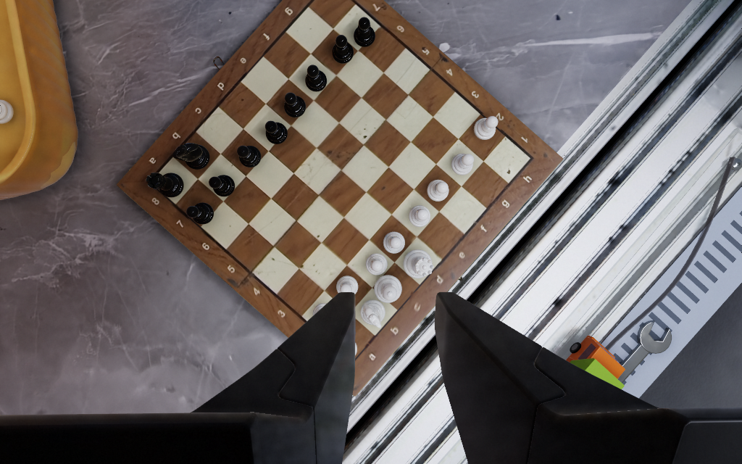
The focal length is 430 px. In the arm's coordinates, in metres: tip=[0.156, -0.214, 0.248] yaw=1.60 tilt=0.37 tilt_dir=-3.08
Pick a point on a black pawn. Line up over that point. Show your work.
Black pawn: pixel (314, 80)
Spot straight below the gripper: (377, 265)
Error right in the picture: about -0.044 m
Error up in the picture: about 0.135 m
Picture right, in the arm's axes = (cos(yaw), sin(yaw)) = (cos(1.60), sin(1.60)) = (-0.029, 1.000)
Picture up, in the arm's axes = (-sin(yaw), cos(yaw)) = (-1.000, -0.029)
Move = error right * picture right + error up * picture up = -0.044 * (-0.029, 1.000) + 0.135 * (-1.000, -0.029) = (-0.134, -0.048) m
Target = tip + move = (0.156, -0.214) + (-0.134, -0.048) = (0.022, -0.262) m
Distance to move = sqrt((-0.134)^2 + (-0.048)^2) = 0.142 m
Lined up before moving (within 0.02 m)? 0.142 >= 0.02, so no
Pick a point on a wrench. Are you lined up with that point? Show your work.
Wrench: pixel (644, 343)
Spot straight below the gripper: (377, 265)
Error right in the picture: about 0.208 m
Error up in the picture: about -0.063 m
Picture right, in the arm's axes = (cos(yaw), sin(yaw)) = (cos(1.60), sin(1.60)) = (-0.029, 1.000)
Picture up, in the arm's axes = (-sin(yaw), cos(yaw)) = (-1.000, -0.029)
Move = error right * picture right + error up * picture up = 0.208 * (-0.029, 1.000) + (-0.063) * (-1.000, -0.029) = (0.057, 0.210) m
Target = tip + move = (0.156, -0.214) + (0.057, 0.210) = (0.213, -0.004) m
Distance to move = sqrt(0.057^2 + 0.210^2) = 0.218 m
Lined up (within 0.02 m)? 0.218 >= 0.02, so no
